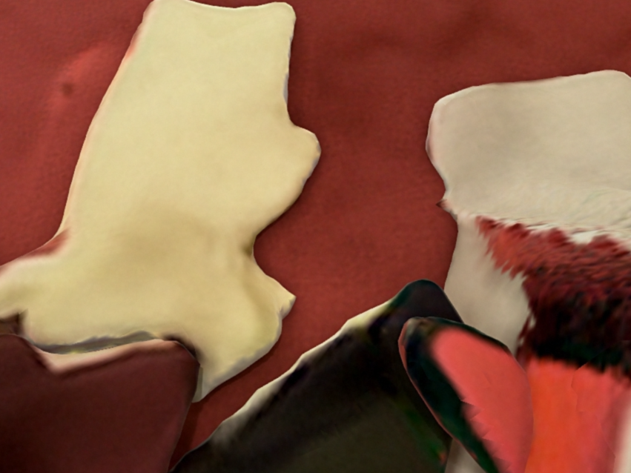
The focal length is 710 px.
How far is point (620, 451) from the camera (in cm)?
23.4
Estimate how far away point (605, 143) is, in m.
0.40
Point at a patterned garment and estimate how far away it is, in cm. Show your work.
Position in the image: (493, 425)
Opposite edges: (424, 317), (527, 461)
Apparent size = sqrt((527 - 424)**2 + (461 - 317)**2) = 177 px
Real size ~ 6.9 cm
Distance from the camera = focal length * real size / apparent size = 710 * 6.9 / 177 = 27.7 cm
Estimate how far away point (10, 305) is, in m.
0.39
